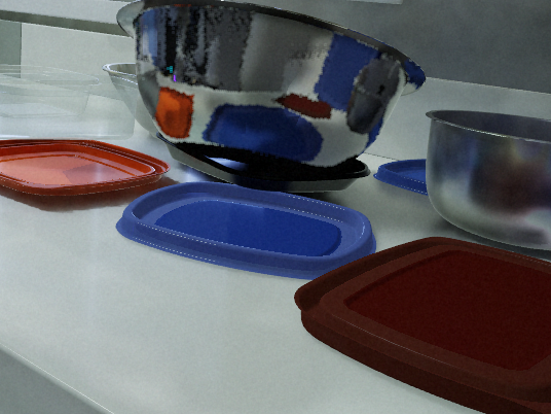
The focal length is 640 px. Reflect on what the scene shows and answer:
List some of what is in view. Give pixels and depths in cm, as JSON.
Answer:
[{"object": "large shiny metal bowl", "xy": [325, 118], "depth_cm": 49.8}, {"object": "red lid", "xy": [475, 349], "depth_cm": 31.2}, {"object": "blue lid", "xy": [315, 251], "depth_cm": 45.3}, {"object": "translucent plastic container", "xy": [13, 98], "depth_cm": 55.3}, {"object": "orange lid", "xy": [17, 160], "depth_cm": 59.6}]

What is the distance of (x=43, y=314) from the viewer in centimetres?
32.2

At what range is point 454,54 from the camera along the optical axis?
2.634 feet

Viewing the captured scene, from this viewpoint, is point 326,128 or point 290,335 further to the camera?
point 326,128

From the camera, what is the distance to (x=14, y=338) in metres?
0.297

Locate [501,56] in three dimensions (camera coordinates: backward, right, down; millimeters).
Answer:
(-774, 269, -180)

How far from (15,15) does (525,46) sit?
98.9cm

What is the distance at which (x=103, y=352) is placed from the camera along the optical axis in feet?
0.966

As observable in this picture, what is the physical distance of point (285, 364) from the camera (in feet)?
1.003

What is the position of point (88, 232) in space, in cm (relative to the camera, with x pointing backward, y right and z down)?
(-44.6, -13.1, 1.8)

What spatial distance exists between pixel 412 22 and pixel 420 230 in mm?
382

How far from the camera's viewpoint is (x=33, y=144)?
2.081ft

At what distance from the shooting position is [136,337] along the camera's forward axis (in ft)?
1.024

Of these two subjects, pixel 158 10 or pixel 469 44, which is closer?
pixel 158 10

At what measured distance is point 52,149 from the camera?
639 mm

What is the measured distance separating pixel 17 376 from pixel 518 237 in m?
0.378

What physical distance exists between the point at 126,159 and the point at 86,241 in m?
0.202
